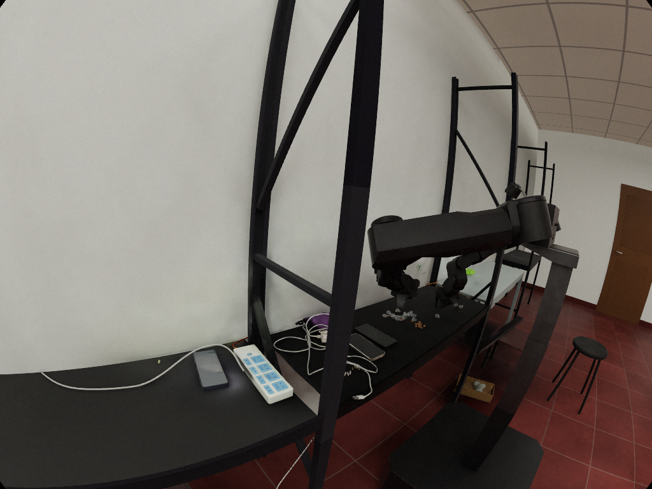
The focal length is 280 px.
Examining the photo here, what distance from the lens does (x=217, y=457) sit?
0.408 metres

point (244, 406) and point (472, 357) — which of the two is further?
point (472, 357)

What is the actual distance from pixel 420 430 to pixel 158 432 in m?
1.076

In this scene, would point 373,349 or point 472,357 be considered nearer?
point 373,349

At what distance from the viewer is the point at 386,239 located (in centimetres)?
59.4

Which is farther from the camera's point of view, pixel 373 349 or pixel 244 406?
pixel 373 349

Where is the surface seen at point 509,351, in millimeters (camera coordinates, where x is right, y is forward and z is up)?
(1700, 2049, -987)

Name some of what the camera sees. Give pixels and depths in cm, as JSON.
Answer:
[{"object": "open tan box", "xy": [483, 395], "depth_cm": 145.5}, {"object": "white power strip", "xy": [258, 366], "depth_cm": 69.8}, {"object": "mobile touchscreen gadget", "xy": [374, 354], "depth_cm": 83.4}, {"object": "grey power bank", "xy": [209, 374], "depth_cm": 63.7}, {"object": "black beam", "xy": [502, 330], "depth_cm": 171.3}]

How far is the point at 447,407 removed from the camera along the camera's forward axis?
3.778 ft

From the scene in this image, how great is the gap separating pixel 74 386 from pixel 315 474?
734mm

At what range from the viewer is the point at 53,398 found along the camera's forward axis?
1.227 feet

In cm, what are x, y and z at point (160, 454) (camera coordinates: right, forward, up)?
(-33.2, 37.2, -41.9)

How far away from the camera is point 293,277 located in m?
0.652

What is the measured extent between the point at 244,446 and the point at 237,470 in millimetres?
809

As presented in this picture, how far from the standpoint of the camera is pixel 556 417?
1.154 m

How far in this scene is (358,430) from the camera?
1268 mm

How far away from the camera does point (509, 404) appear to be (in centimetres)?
68.4

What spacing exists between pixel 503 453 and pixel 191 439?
1.239 metres
